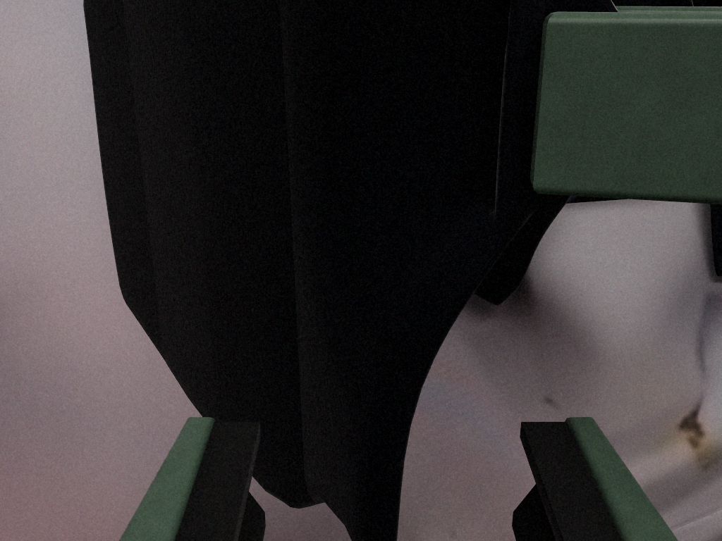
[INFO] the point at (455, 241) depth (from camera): 11 centimeters
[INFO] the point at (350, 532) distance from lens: 14 centimeters
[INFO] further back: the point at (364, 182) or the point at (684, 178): The point at (364, 182)
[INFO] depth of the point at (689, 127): 9 centimeters
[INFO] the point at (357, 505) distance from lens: 14 centimeters
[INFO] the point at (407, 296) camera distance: 12 centimeters
